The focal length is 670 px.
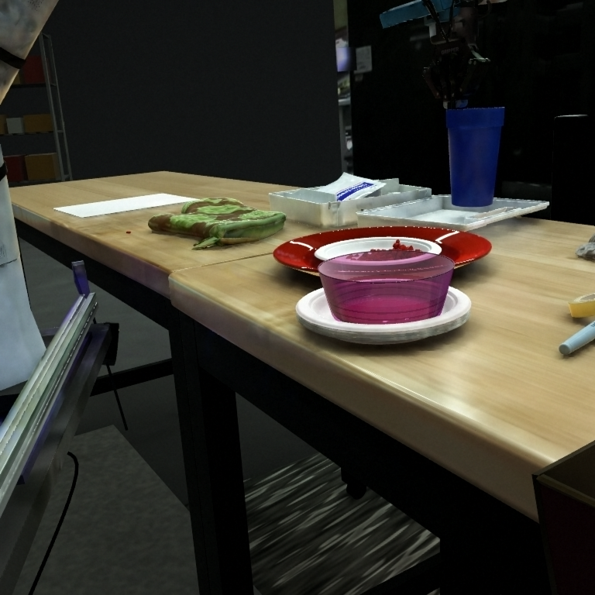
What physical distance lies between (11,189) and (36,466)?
63.48 inches

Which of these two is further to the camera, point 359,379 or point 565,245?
point 565,245

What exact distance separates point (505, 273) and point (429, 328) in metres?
0.258

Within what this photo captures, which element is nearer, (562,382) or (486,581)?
(562,382)

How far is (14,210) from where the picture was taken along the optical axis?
173.4 centimetres

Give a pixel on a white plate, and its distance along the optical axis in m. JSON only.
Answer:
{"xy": [455, 311], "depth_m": 0.553}

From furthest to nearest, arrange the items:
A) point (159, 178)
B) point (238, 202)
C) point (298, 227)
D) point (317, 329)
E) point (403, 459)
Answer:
point (159, 178)
point (238, 202)
point (298, 227)
point (317, 329)
point (403, 459)

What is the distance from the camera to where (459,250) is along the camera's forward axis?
80.5 centimetres

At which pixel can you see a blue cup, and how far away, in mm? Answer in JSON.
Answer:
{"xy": [469, 125], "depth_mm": 1004}

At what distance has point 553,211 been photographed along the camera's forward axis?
4.958 feet

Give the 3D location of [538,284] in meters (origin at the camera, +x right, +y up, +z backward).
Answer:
(0.252, 0.013, -0.698)

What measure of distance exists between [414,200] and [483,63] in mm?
243

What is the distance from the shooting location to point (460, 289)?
2.294 feet

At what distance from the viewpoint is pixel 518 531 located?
0.412 metres

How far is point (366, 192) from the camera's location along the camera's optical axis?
3.660 feet

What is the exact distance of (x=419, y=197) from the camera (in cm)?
116.0

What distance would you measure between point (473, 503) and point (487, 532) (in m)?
0.019

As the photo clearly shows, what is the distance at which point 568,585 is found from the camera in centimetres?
25.9

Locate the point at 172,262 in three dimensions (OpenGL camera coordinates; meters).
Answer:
(-0.171, 0.048, -0.913)

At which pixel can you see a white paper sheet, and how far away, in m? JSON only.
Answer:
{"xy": [103, 207], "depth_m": 1.505}
